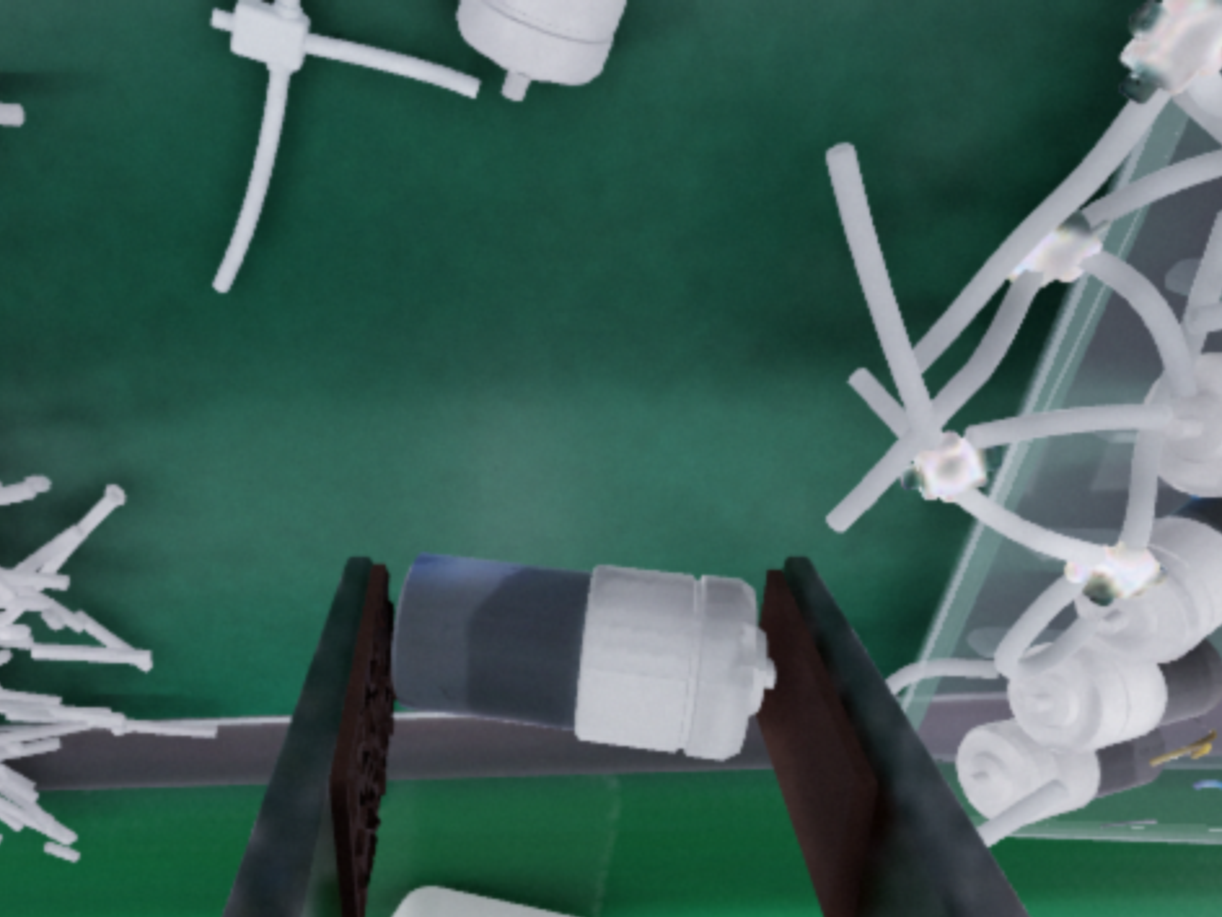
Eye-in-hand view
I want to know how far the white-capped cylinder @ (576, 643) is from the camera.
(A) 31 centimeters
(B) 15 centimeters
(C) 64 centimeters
(B)

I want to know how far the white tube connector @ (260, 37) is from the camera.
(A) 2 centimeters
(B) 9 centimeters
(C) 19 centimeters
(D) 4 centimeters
(C)

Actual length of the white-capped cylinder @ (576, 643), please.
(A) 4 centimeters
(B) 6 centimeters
(B)

